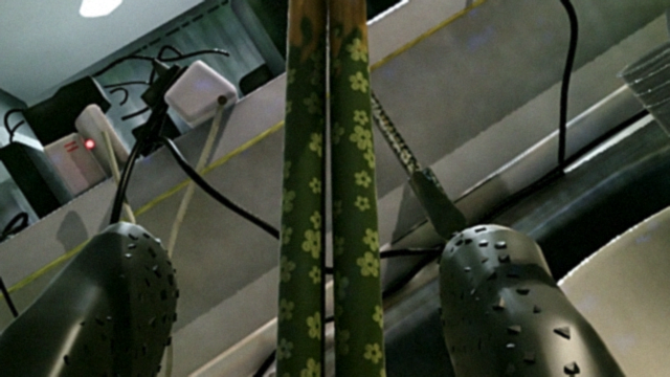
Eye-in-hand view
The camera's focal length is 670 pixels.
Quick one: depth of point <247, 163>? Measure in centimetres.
71.9 centimeters

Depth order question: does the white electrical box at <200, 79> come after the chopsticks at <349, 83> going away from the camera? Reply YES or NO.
YES

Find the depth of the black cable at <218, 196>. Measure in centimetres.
59.6 centimeters

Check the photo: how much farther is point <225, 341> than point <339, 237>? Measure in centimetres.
59.6 centimeters

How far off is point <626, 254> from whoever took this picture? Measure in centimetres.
25.0 centimeters

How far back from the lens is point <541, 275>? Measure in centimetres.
7.9 centimeters

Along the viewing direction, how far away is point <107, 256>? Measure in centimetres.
8.2 centimeters

